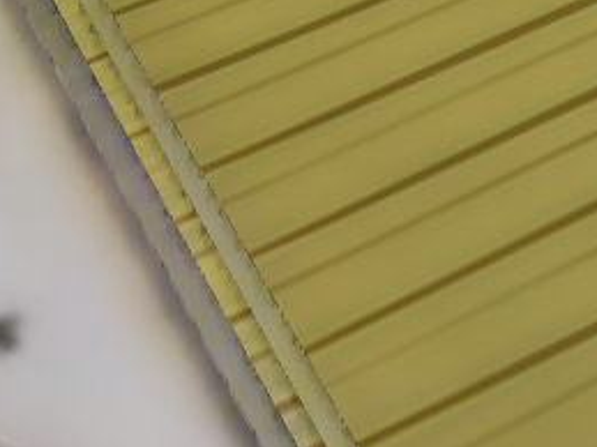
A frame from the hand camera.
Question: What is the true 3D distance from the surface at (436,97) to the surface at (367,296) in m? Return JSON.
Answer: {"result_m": 0.059}

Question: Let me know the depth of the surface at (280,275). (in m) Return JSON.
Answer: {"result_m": 0.309}

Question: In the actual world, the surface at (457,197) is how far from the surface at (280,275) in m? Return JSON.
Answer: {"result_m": 0.047}

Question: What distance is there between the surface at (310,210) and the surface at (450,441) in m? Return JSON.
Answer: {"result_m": 0.065}

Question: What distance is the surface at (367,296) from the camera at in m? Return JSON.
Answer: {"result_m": 0.306}

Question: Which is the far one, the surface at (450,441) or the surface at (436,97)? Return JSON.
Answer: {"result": "surface at (436,97)"}

